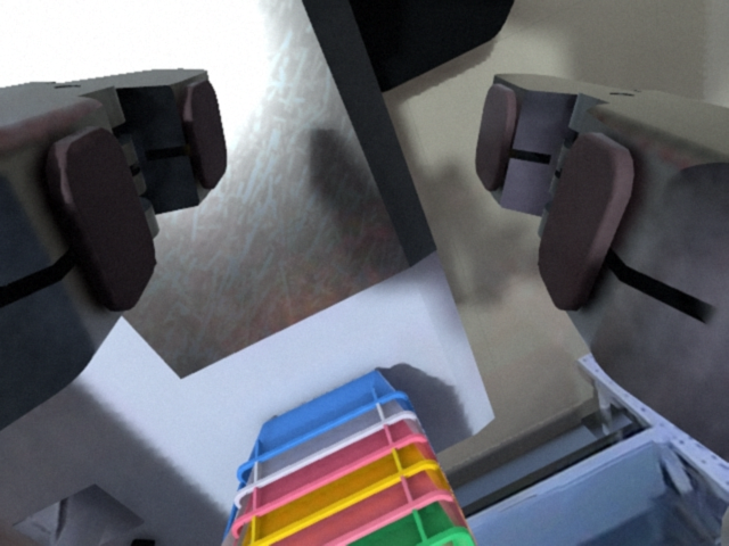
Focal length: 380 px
- How far is the blue plastic bin at pixel 277,438 from where the picture was taken in centimetres? Leave out the unit.
= 39.3
- By how much does the camera's distance to pixel 378,248 exceed its distance to pixel 689,116 in centimetres? Leave out the unit.
= 31.3
- Which has the larger distance to the camera, pixel 42,200 or pixel 63,3?
= pixel 63,3
- Depth of pixel 62,75 from the viewer in centimetres? Leave out the unit.
= 26.6
- How far into the scene is pixel 677,105, counting from the camera in centimetres? Leave out the unit.
= 7.2
